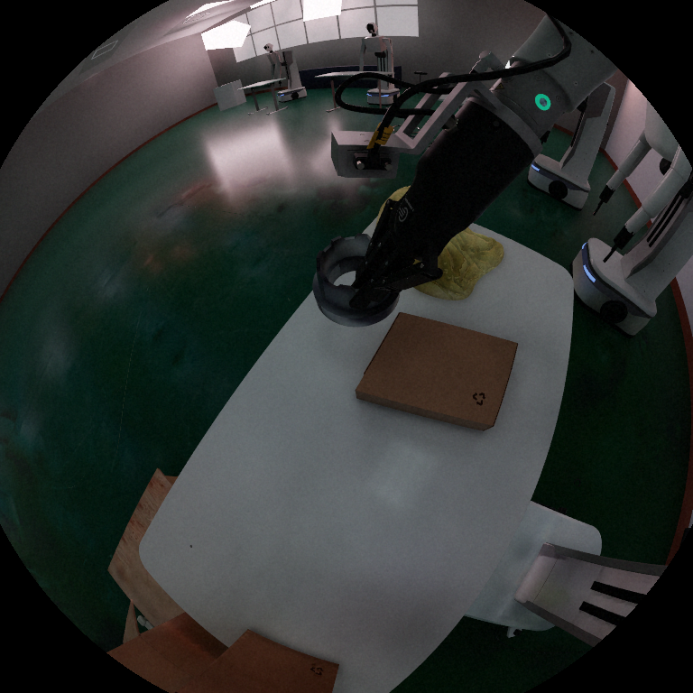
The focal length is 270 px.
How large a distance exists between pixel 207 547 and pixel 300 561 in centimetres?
18.2

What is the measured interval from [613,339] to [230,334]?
2420 millimetres

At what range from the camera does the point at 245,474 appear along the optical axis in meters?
0.419

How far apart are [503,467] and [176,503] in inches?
24.42

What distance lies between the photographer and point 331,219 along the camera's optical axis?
5.842 ft

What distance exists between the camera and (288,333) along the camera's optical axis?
1.783 ft

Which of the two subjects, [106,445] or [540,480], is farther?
[106,445]

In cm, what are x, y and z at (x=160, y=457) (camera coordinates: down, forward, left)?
(58.8, 110.3, 99.2)

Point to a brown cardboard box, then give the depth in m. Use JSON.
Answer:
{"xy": [408, 362], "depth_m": 0.436}

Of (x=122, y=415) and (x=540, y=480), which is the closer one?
(x=540, y=480)

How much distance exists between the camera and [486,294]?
0.545 metres

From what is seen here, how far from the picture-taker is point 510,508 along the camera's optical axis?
344 millimetres

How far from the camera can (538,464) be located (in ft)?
1.215

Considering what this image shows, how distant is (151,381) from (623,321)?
3010mm

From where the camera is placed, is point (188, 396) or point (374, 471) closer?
point (374, 471)

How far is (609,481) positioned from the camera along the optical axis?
0.793m

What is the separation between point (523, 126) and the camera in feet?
0.370

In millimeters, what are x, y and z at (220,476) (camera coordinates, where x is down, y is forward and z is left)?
(241, 418, 232)
